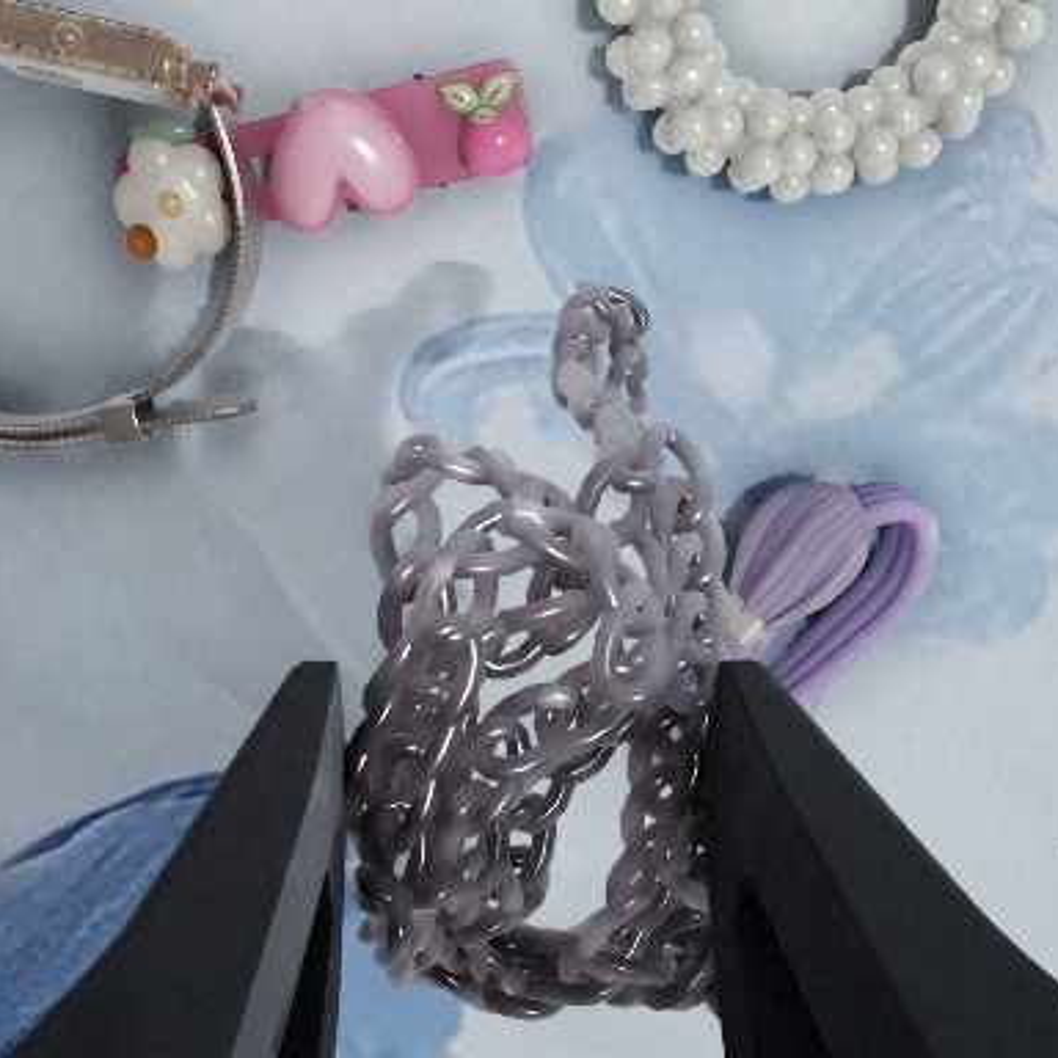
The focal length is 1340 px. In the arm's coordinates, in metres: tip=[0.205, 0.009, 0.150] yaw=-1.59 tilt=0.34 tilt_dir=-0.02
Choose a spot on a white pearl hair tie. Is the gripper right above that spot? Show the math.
White pearl hair tie: at (717, 125)
Going straight down, the gripper lands at: (491, 350)
Error right in the picture ≈ 0.030 m
Error up in the picture ≈ 0.035 m
Picture right, in the arm's axes = (cos(yaw), sin(yaw)) = (cos(-1.59), sin(-1.59)) = (-0.019, -1.000)
Picture up, in the arm's axes = (-sin(yaw), cos(yaw)) = (1.000, -0.019)
Move = error right × picture right + error up × picture up = 0.030 × (-0.019, -1.000) + 0.035 × (1.000, -0.019) = (0.034, -0.031) m
Goal = tip + move = (0.205, 0.009) + (0.034, -0.031) = (0.239, -0.022) m
Length of the move = √(0.034² + (-0.031)²) = 0.046 m
Lined up (within 0.02 m)? 0.046 ≥ 0.02, so no
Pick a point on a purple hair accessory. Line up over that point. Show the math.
Purple hair accessory: at (808, 527)
Going straight down, the gripper lands at: (491, 350)
Error right in the picture ≈ 0.048 m
Error up in the picture ≈ -0.024 m
Picture right, in the arm's axes = (cos(yaw), sin(yaw)) = (cos(-1.59), sin(-1.59)) = (-0.019, -1.000)
Picture up, in the arm's axes = (-sin(yaw), cos(yaw)) = (1.000, -0.019)
Move = error right × picture right + error up × picture up = 0.048 × (-0.019, -1.000) + (-0.024) × (1.000, -0.019) = (-0.025, -0.048) m
Goal = tip + move = (0.205, 0.009) + (-0.025, -0.048) = (0.180, -0.039) m
Length of the move = √((-0.025)² + (-0.048)²) = 0.054 m
Lined up before moving (within 0.02 m)? 0.054 ≥ 0.02, so no
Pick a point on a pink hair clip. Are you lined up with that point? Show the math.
Pink hair clip: at (406, 144)
Going straight down, the gripper lands at: (491, 350)
Error right in the picture ≈ -0.013 m
Error up in the picture ≈ 0.031 m
Picture right, in the arm's axes = (cos(yaw), sin(yaw)) = (cos(-1.59), sin(-1.59)) = (-0.019, -1.000)
Picture up, in the arm's axes = (-sin(yaw), cos(yaw)) = (1.000, -0.019)
Move = error right × picture right + error up × picture up = -0.013 × (-0.019, -1.000) + 0.031 × (1.000, -0.019) = (0.031, 0.012) m
Goal = tip + move = (0.205, 0.009) + (0.031, 0.012) = (0.236, 0.021) m
Length of the move = √(0.031² + 0.012²) = 0.033 m
Lined up (within 0.02 m)? 0.033 ≥ 0.02, so no
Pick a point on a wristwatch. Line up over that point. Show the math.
Wristwatch: at (53, 34)
Going straight down, the gripper lands at: (491, 350)
Error right in the picture ≈ -0.056 m
Error up in the picture ≈ 0.046 m
Picture right, in the arm's axes = (cos(yaw), sin(yaw)) = (cos(-1.59), sin(-1.59)) = (-0.019, -1.000)
Picture up, in the arm's axes = (-sin(yaw), cos(yaw)) = (1.000, -0.019)
Move = error right × picture right + error up × picture up = -0.056 × (-0.019, -1.000) + 0.046 × (1.000, -0.019) = (0.047, 0.055) m
Goal = tip + move = (0.205, 0.009) + (0.047, 0.055) = (0.252, 0.064) m
Length of the move = √(0.047² + 0.055²) = 0.072 m
Lined up before moving (within 0.02 m)? 0.072 ≥ 0.02, so no
